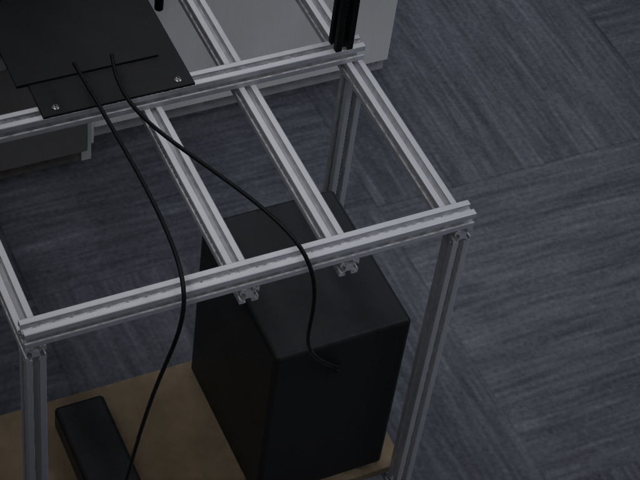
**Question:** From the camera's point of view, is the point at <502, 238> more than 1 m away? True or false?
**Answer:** True.

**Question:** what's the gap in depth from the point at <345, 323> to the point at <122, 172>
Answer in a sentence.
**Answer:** Behind the point at <345, 323>, at a greater camera distance, sits the point at <122, 172>, by 0.60 m.

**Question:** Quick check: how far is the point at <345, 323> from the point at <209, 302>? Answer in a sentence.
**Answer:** The point at <345, 323> and the point at <209, 302> sit about 0.20 m from each other.

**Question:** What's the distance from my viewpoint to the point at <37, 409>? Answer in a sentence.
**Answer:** The camera sees the point at <37, 409> at a depth of 1.69 m.

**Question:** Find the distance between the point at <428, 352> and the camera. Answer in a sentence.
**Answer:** The distance from the camera to the point at <428, 352> comes out to 1.90 m.

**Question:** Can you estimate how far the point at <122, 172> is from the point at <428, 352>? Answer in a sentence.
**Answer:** Measured in 3D, the distance from the point at <428, 352> to the point at <122, 172> is 0.73 m.

